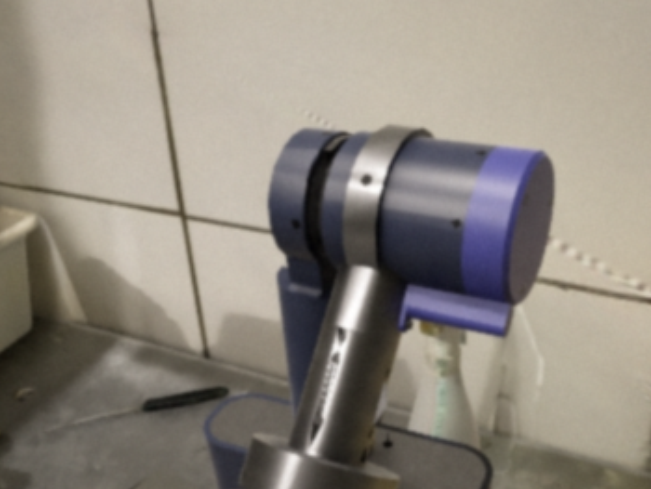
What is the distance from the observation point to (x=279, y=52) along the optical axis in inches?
28.51

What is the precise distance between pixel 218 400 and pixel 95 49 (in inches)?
16.70

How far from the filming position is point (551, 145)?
25.06 inches

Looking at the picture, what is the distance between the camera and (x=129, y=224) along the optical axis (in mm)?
926

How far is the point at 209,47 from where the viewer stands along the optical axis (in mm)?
760

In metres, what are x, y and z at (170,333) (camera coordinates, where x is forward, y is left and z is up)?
(0.981, 0.208, -0.121)

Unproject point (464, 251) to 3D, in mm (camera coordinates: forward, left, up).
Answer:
(262, -49, -3)

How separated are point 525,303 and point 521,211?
1.562ft

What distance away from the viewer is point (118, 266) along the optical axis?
971mm

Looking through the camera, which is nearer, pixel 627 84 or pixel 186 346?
pixel 627 84

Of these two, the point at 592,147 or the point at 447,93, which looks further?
the point at 447,93

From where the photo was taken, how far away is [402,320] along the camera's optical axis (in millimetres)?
286

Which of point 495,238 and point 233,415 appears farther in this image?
point 233,415

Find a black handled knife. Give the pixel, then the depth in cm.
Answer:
(211,393), 88.6 cm

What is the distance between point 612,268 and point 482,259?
1.459 feet

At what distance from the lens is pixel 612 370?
69.6cm

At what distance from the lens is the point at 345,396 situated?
0.275 metres

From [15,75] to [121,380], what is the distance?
0.391 meters
